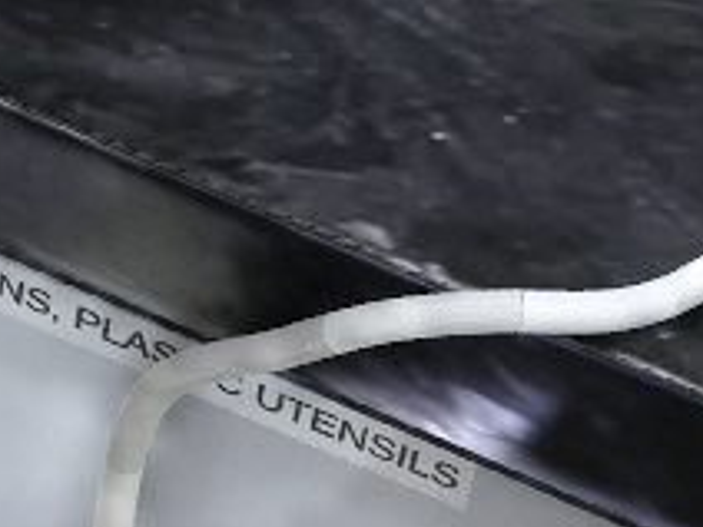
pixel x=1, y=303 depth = 27.5 in
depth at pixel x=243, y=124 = 26.2 in
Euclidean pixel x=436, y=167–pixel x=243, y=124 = 1.6 in
